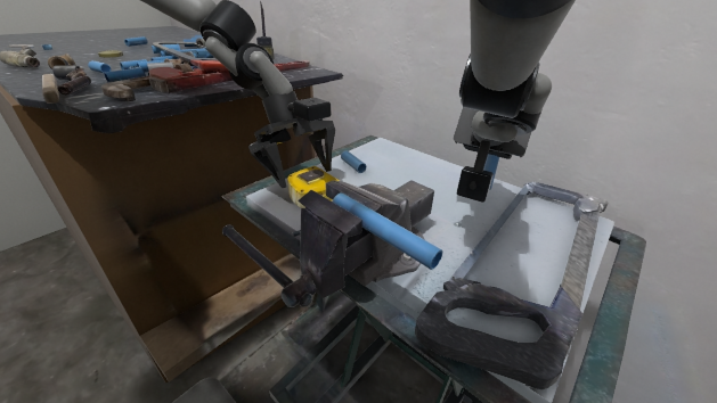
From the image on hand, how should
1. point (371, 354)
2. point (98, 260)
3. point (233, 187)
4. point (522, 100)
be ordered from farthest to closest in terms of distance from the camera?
point (371, 354)
point (233, 187)
point (98, 260)
point (522, 100)

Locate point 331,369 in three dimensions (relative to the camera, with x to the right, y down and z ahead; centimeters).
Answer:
(-9.0, 56.3, 111.6)

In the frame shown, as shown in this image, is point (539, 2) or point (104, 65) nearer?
point (539, 2)

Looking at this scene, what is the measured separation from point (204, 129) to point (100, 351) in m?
0.93

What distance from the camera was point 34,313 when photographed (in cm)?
128.9

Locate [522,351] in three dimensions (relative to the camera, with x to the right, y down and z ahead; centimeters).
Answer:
(16.3, 14.8, 32.3)

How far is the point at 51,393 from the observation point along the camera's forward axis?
105.1 centimetres

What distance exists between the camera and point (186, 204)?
2.840ft

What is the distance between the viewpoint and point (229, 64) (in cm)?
49.4

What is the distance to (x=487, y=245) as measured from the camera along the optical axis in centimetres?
46.6

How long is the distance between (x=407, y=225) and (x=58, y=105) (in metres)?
0.60

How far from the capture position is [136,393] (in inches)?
41.40

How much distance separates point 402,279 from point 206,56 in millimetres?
809

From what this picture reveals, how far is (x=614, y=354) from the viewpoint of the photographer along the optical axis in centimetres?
36.3

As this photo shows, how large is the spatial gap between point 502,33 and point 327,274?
278 millimetres

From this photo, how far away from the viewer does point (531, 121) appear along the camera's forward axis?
33.9 centimetres
